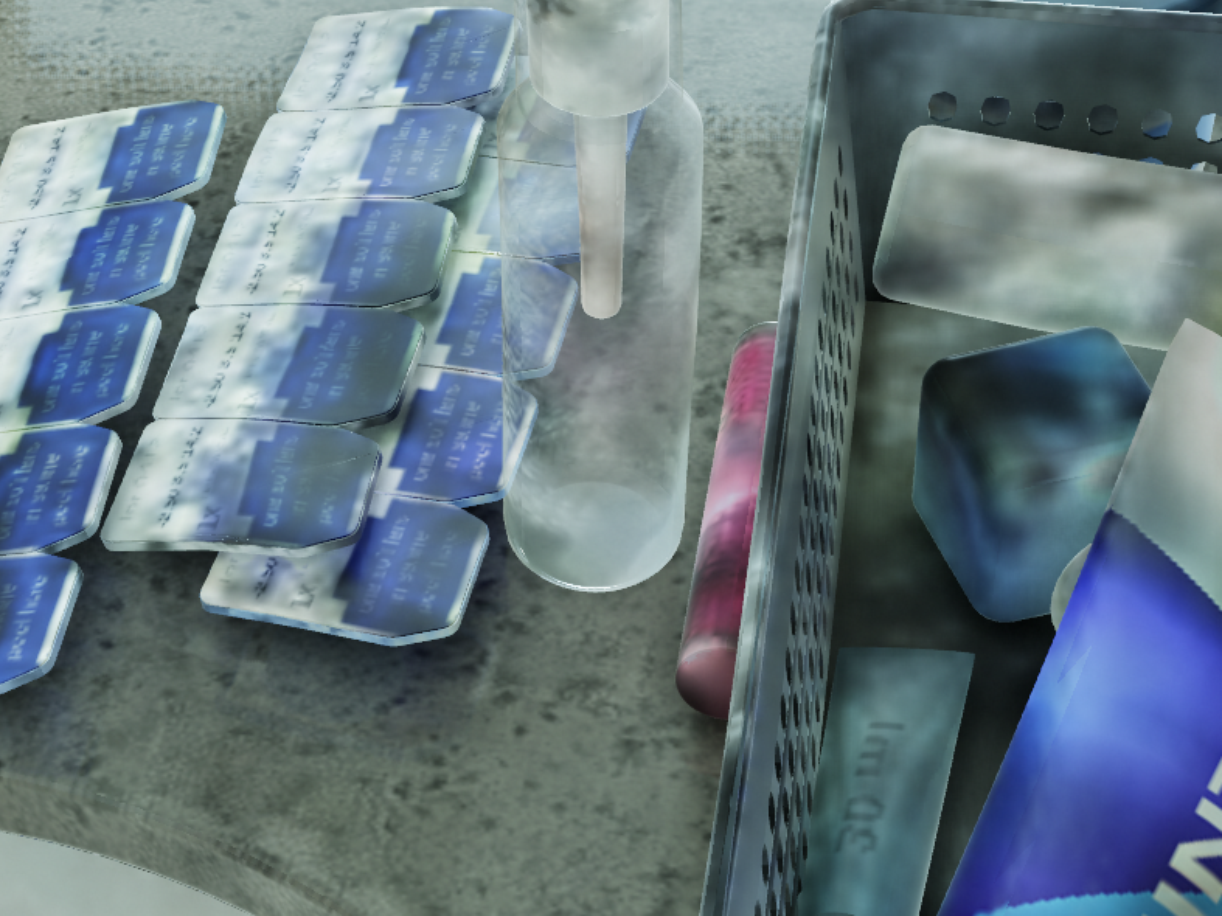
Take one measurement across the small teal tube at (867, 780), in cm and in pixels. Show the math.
True span ~ 1.9 cm
Edges: (816, 772), (945, 794)
Apparent span = sqrt((945 - 816)**2 + (794 - 772)**2) = 131 px
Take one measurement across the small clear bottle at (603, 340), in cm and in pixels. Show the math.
True span ~ 2.9 cm
Edges: (503, 340), (695, 340)
Apparent span = 695 - 503 = 192 px
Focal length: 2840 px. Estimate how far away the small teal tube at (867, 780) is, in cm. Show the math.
Depth = focal length * true span / apparent span = 2840 * 1.9 / 131 = 41.2 cm
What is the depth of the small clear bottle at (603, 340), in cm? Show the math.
Depth = focal length * true span / apparent span = 2840 * 2.9 / 192 = 42.9 cm
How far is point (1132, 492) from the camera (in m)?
0.408
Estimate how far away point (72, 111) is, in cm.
55.3
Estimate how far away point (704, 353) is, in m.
0.492
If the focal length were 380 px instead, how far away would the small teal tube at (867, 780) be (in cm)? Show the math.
Depth = focal length * true span / apparent span = 380 * 1.9 / 131 = 5.5 cm
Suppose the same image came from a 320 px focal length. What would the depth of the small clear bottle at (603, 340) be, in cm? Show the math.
Depth = focal length * true span / apparent span = 320 * 2.9 / 192 = 4.8 cm
